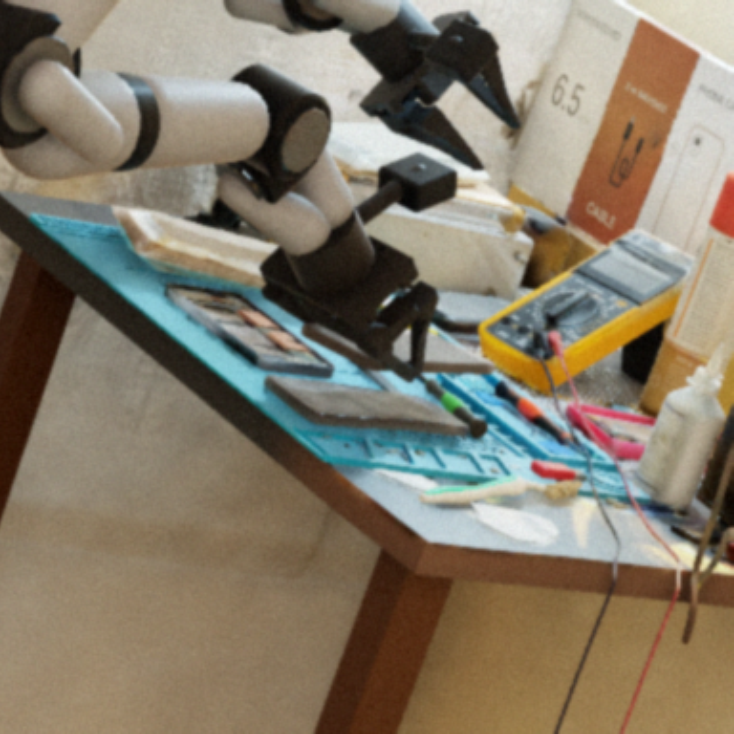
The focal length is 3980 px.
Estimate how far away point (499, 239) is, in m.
3.275
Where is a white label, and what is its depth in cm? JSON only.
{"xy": [490, 517], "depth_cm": 274.9}
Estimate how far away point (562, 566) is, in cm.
273.2
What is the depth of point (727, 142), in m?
3.234
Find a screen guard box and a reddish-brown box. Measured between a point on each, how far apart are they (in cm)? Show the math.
Screen guard box: pixel (562, 127), depth ≈ 342.1 cm
Reddish-brown box: pixel (626, 180), depth ≈ 333.5 cm
Gap in the image plane ≈ 6.8 cm
Depth gap = 342.1 − 333.5 = 8.6 cm
Straight-line distance = √(gap in the image plane² + depth gap²) = √(6.8² + 8.6²) = 11.0 cm
